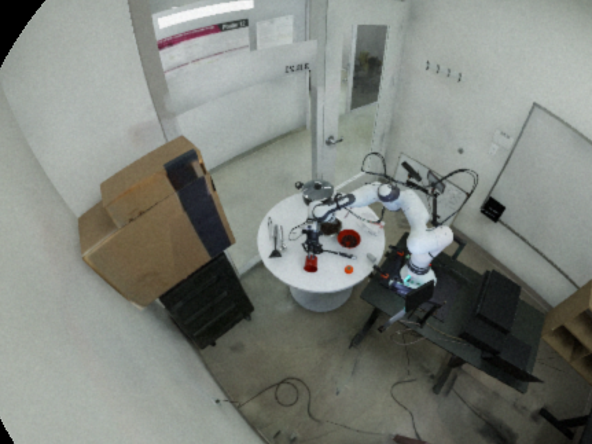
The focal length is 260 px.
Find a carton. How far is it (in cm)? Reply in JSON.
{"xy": [195, 219], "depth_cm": 117.1}
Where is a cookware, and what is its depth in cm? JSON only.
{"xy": [316, 191], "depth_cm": 190.4}
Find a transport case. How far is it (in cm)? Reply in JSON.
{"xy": [202, 320], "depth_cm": 164.9}
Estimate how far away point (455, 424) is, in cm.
163.5
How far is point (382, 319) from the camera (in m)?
2.216
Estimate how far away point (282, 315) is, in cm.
219.9
